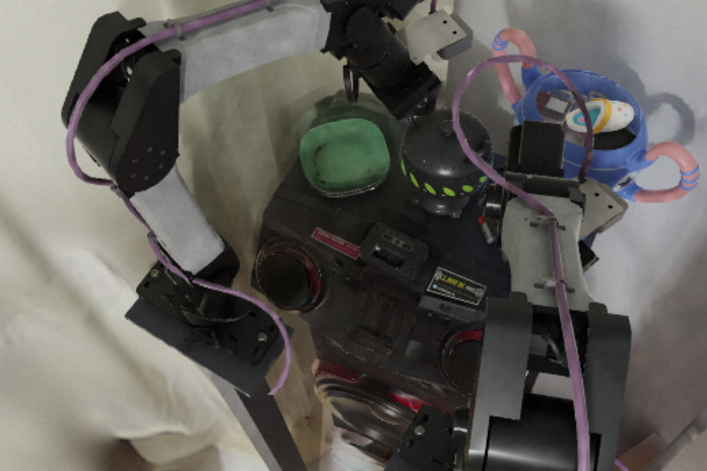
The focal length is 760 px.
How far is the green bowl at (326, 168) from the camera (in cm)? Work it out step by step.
Real span ≈ 13.3 cm
Opposite edges: (302, 165), (386, 147)
Apparent span = √((386 − 302)² + (165 − 147)²) = 86 px
Distance = focal length × real span ÷ apparent span = 760 × 13.3 ÷ 86 = 117.5 cm
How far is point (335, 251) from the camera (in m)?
1.13
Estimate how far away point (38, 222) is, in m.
1.03
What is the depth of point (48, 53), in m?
0.78
